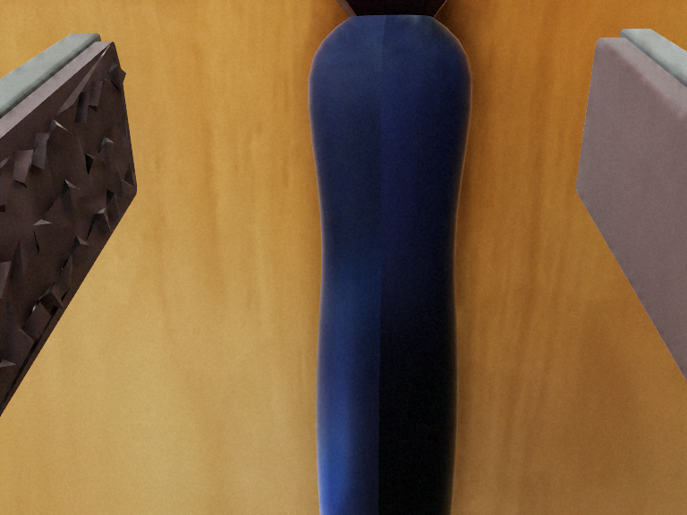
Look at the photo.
Tell me the distance from the viewpoint to the spot at <131, 76>. Answer in a sentence.
=> I'd say 18 centimeters.
What's the camera depth reading for the spot at <623, 394>? Answer in a sentence.
=> I'd estimate 19 centimeters.
Is the spot at <328, 114> further away from the camera than the spot at <0, 253>?
=> Yes.
